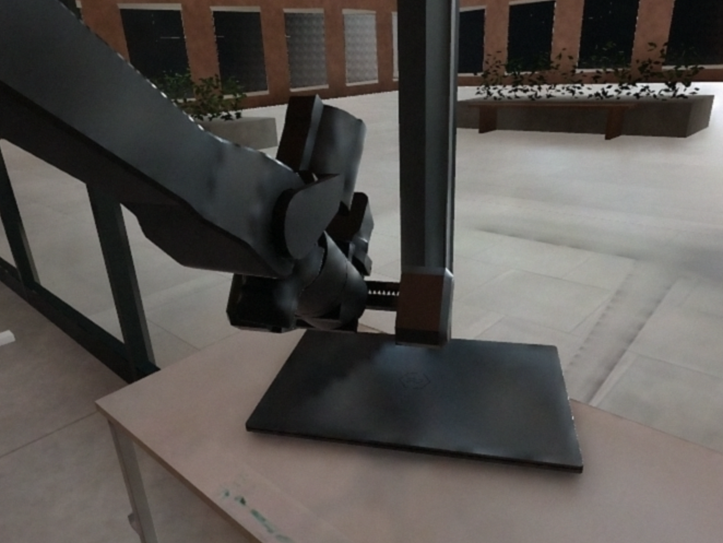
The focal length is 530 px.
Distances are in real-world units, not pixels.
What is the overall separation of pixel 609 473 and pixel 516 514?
12.2cm

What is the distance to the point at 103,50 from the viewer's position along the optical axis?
16.9 cm

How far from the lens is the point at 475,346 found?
2.518ft

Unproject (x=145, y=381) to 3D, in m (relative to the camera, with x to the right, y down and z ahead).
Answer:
(-0.316, 0.161, 0.757)

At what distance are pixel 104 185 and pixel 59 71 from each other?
2.30 inches

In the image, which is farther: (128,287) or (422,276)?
(128,287)

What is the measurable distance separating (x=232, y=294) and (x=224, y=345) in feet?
1.42

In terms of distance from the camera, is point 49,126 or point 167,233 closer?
point 49,126

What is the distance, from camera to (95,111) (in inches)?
6.64

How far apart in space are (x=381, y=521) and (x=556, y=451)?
20.0 centimetres

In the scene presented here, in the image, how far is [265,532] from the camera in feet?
1.64

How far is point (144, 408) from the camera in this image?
696 millimetres

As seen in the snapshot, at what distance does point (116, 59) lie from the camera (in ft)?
0.57

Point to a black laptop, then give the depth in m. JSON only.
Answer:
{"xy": [492, 413], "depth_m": 0.624}

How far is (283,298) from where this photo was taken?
302mm

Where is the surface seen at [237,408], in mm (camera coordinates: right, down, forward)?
(-164, 181, 689)

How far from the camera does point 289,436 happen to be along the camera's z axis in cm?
61.2

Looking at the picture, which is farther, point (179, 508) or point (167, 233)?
point (179, 508)
